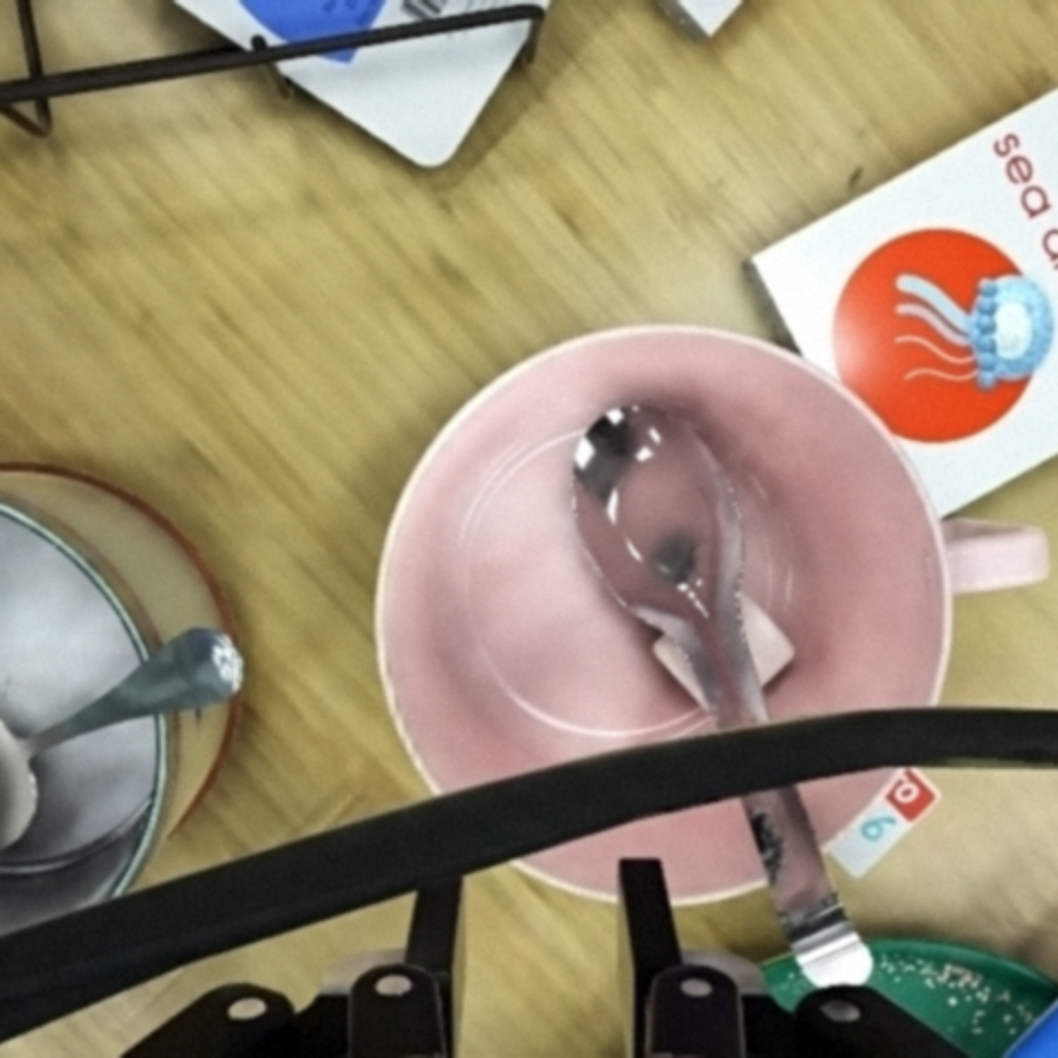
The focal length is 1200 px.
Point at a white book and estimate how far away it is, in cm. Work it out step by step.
Position in the image: (973, 296)
Endpoints: (902, 174), (1056, 453)
Size in the image = √((1056 - 902)² + (453 - 174)²) = 319 px
Actual size ≈ 8.9 cm
Depth = focal length · actual size / size in the image = 1200 · 8.9 / 319 = 33.5 cm
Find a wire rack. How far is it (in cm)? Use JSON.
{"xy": [62, 87], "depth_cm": 27.7}
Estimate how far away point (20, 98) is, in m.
0.277
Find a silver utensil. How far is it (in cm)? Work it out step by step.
Position in the image: (673, 541)
Endpoints: (629, 405), (701, 694)
Size in the image = √((701 - 629)² + (694 - 405)²) = 298 px
Actual size ≈ 8.2 cm
Depth = focal length · actual size / size in the image = 1200 · 8.2 / 298 = 33.0 cm
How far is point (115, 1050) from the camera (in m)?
0.348
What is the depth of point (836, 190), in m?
0.342
